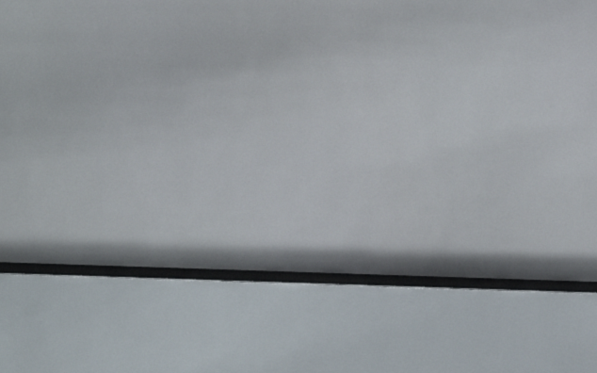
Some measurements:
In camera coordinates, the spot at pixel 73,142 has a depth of 0.135 m.
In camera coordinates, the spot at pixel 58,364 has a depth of 0.134 m.
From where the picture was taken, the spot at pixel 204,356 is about 0.135 m away.
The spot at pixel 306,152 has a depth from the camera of 0.138 m.
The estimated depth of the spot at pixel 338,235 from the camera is 0.139 m.
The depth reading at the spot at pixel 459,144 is 0.139 m.
